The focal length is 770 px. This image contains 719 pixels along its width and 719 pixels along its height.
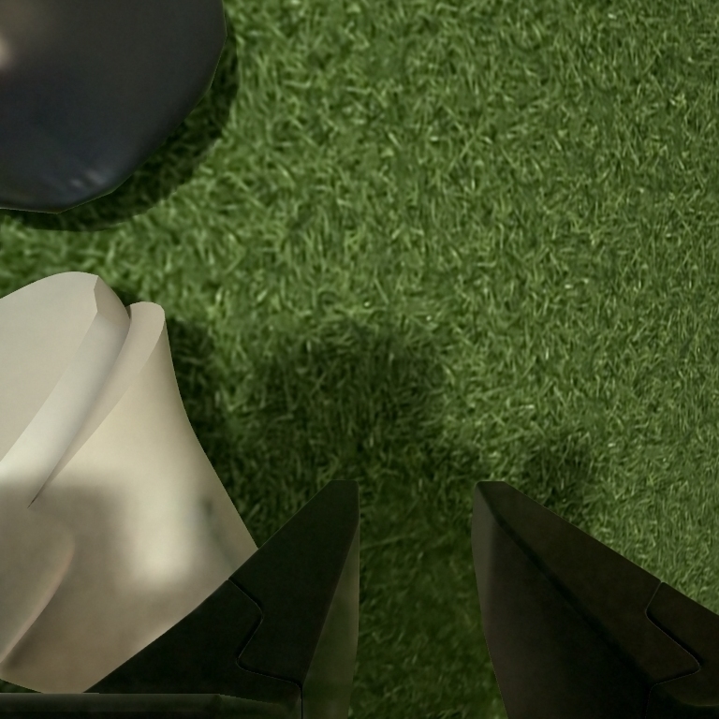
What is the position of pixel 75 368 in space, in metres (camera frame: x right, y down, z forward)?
(-0.063, 0.002, 0.170)

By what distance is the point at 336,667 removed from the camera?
0.08 meters

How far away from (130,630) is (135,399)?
0.06 m

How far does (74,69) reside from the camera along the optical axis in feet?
0.61

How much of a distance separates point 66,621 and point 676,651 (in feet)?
0.48

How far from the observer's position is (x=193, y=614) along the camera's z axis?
67mm

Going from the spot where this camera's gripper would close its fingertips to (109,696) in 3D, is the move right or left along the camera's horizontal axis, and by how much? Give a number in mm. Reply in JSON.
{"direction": "left", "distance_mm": 20}

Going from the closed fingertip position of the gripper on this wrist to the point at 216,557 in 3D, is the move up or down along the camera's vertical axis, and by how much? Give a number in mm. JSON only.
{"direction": "down", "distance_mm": 29}

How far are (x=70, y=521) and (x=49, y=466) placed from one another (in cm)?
1.3

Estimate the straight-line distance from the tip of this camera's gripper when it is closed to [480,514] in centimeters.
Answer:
1.1

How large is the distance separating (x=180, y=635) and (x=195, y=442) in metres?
0.14

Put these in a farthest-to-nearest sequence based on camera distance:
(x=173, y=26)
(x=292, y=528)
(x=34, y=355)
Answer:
(x=173, y=26) > (x=34, y=355) > (x=292, y=528)

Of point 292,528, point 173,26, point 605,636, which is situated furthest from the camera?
point 173,26

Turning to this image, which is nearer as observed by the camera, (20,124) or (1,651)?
(1,651)

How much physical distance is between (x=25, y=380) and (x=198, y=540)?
5.7 cm

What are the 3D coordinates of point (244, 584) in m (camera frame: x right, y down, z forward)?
(-0.011, 0.021, 0.073)

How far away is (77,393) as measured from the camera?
0.17 metres

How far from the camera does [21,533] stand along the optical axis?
5.97 inches

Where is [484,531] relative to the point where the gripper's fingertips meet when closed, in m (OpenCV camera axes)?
(0.008, 0.000, -0.010)

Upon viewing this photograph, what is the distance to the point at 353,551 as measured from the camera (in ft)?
0.29

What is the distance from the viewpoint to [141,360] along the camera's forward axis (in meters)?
0.17

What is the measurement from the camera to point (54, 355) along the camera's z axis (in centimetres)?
17.4

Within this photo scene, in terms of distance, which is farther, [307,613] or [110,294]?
[110,294]

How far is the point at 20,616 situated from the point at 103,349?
0.197ft

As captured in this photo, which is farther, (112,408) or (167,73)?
(167,73)

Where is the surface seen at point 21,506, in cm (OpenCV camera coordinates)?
(-6.7, 2.9, 15.2)

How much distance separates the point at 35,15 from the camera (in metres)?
0.18
